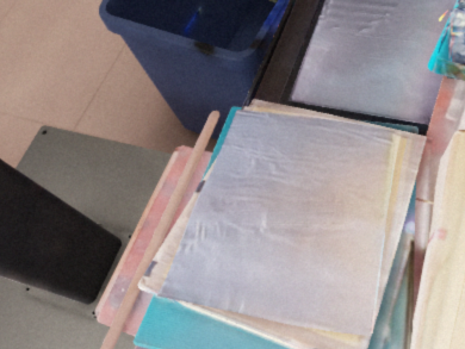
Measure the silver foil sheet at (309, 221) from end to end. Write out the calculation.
True size ≈ 19.8 cm
Endpoints: (195, 203), (383, 234)
Size in pixels = √((383 - 195)² + (234 - 203)²) = 191 px
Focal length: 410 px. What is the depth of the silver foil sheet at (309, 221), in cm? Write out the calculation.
Depth = focal length × true size / size in pixels = 410 × 19.8 / 191 = 42.5 cm
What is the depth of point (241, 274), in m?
0.386
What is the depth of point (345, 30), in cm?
59.0
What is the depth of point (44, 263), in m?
0.640
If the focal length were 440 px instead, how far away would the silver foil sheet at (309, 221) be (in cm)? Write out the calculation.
Depth = focal length × true size / size in pixels = 440 × 19.8 / 191 = 45.6 cm
